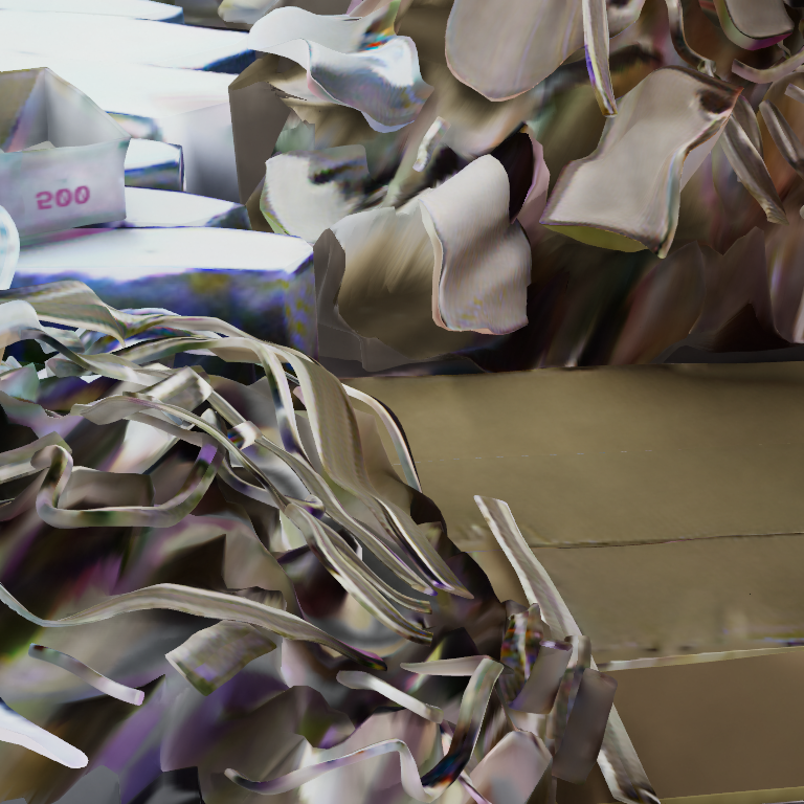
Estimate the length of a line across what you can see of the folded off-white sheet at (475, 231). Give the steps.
Real size: about 9.6 cm
Edge pixels: (467, 165), (488, 333)
Size in pixels = sqrt((488 - 467)^2 + (333 - 165)^2) = 169 px
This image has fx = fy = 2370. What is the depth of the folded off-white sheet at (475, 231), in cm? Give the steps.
Distance from the camera = focal length * real size / size in pixels = 2370 * 9.6 / 169 = 134.6 cm
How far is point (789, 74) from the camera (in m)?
1.328
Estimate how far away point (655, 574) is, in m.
1.136
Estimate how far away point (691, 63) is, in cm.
135.5
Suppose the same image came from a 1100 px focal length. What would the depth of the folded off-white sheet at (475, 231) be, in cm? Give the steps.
Distance from the camera = focal length * real size / size in pixels = 1100 * 9.6 / 169 = 62.5 cm
